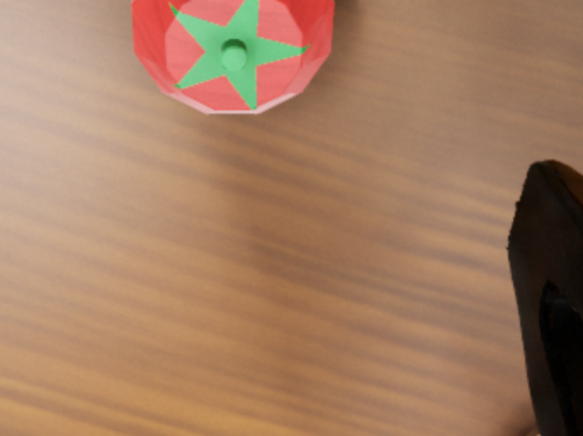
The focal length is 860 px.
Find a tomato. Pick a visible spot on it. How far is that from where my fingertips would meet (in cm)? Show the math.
Where the fingertips would meet: at (248, 212), depth ≈ 9.8 cm
Tomato: at (204, 50), depth ≈ 13.9 cm
Ahead = object depth - fingertip depth = 13.9 - 9.8 = 4.1 cm
Right of the fingertips ≈ -0.6 cm
Down from the fingertips ≈ -2.2 cm
Distance = sqrt(ahead^2 + right^2 + down^2) = sqrt(4.1^2 + (-0.6)^2 + (-2.2)^2) = 4.7 cm
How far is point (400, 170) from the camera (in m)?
0.185
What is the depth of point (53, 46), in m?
0.170
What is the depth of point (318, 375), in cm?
21.6
